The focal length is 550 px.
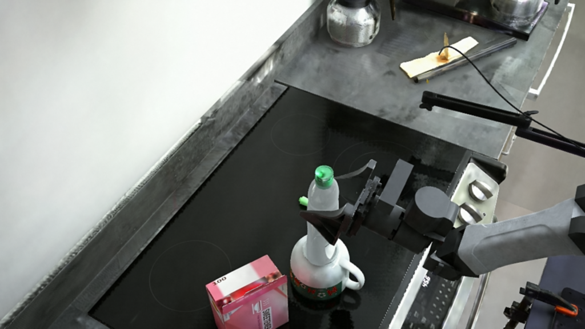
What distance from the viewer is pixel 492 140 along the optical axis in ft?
4.540

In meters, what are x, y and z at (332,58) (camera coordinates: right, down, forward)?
(0.117, -0.312, 1.620)

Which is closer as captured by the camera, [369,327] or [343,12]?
[369,327]

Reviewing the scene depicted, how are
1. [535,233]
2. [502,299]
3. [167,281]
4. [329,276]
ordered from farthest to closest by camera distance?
[502,299]
[167,281]
[329,276]
[535,233]

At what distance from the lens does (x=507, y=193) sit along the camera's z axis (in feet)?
8.070

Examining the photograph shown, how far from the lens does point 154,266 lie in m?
1.151

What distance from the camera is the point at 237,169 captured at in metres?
1.331

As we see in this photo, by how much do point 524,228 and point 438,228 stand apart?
0.123 meters

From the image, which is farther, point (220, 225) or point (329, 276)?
point (220, 225)

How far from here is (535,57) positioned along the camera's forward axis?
160.9cm

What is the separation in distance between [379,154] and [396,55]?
1.342ft

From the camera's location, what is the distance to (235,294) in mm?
951

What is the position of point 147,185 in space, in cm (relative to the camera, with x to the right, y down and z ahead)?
(-31.3, 4.6, 118.9)

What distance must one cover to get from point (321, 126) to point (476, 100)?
0.432 meters

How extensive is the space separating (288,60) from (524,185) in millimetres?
1441

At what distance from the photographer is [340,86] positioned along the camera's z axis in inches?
60.34

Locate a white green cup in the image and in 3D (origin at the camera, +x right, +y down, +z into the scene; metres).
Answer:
(312, 278), at (0.039, 0.217, 1.046)

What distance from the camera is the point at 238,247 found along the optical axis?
118.0 centimetres

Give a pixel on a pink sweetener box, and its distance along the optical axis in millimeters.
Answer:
(261, 290), 924 millimeters
